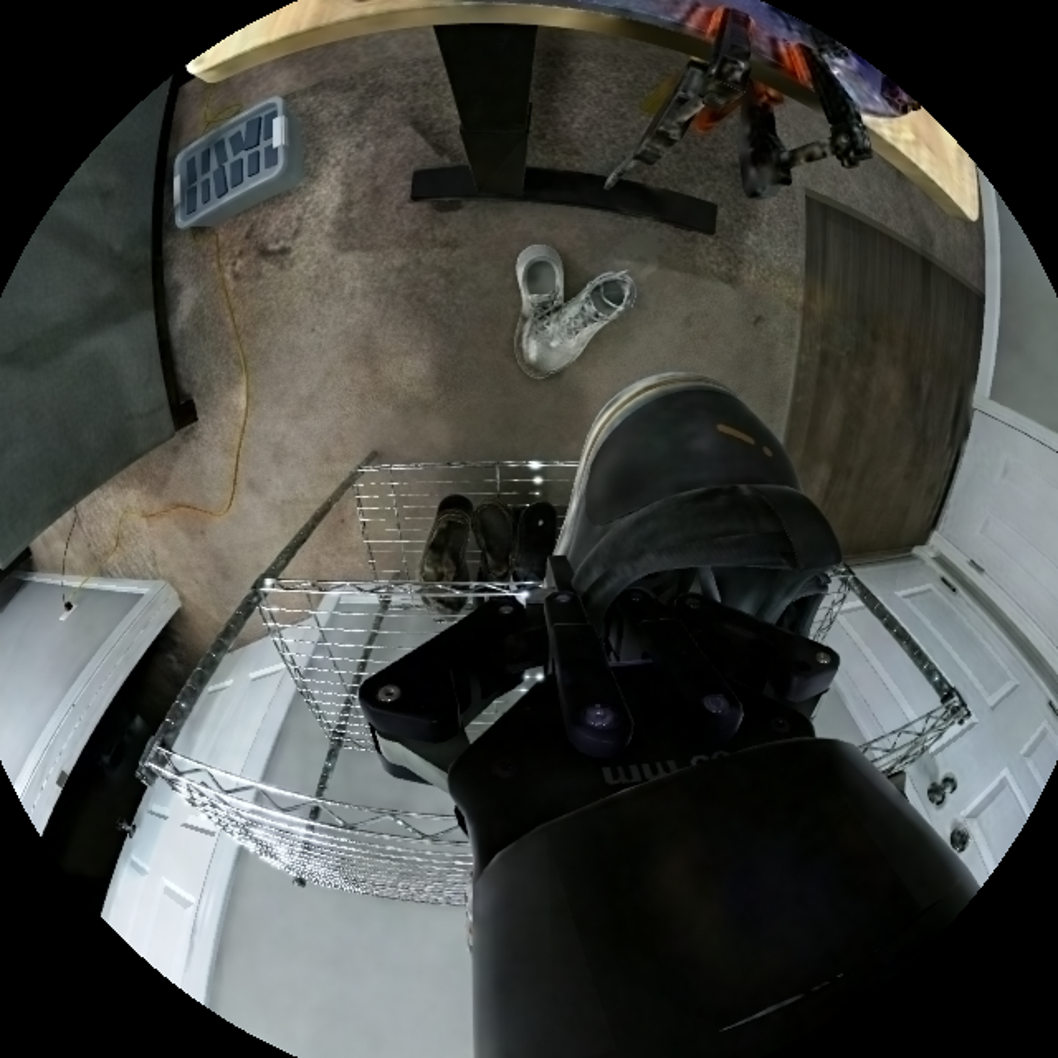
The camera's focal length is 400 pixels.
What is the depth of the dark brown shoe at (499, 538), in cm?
89.8
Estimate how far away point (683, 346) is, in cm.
84.6
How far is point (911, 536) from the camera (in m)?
1.178
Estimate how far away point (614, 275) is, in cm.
69.4
